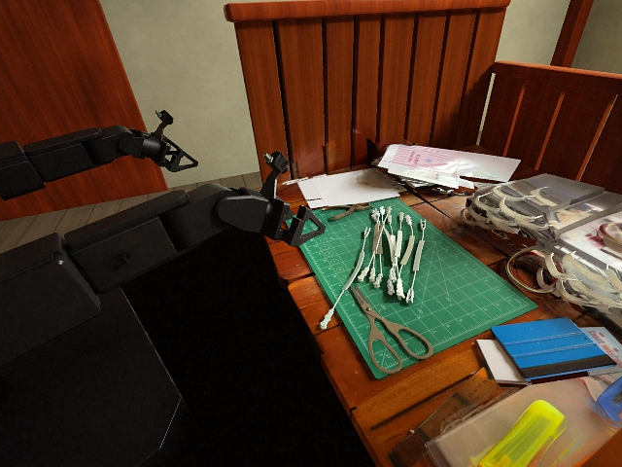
Query: Who's farther from the camera here, the spot at pixel (519, 309) or the blue squeegee near (573, 349)?
Result: The spot at pixel (519, 309).
Query: How far is the yellow cutter knife near (526, 436) from me, looking through this camera?
Result: Approx. 0.328 m.
Query: quick q: the white plastic strip near (354, 273) under 0.3 m from the cam?
Result: No.
Query: Depth comparison between the spot at pixel (620, 378) and the white card sheet near (380, 188): which is farther?
Result: The white card sheet near (380, 188).
